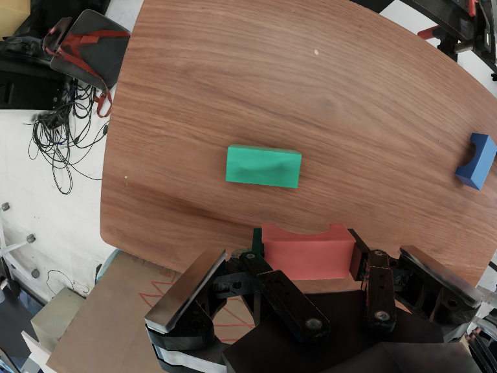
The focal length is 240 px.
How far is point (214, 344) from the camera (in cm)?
7.1
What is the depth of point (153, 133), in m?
0.22
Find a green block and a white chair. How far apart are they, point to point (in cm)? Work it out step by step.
Green block: at (276, 171), depth: about 19.0 cm
White chair: at (32, 240), depth: about 113.3 cm
Difference across the image: about 158.6 cm
Depth difference = 113.3 - 19.0 = 94.3 cm
Total distance = sqrt(difference across the image^2 + depth difference^2) = sqrt(158.6^2 + 94.3^2) = 184.5 cm
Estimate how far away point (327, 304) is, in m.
0.08
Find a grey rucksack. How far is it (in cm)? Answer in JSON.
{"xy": [92, 46], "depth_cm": 68.4}
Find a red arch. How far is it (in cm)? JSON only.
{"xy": [281, 248], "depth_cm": 13.8}
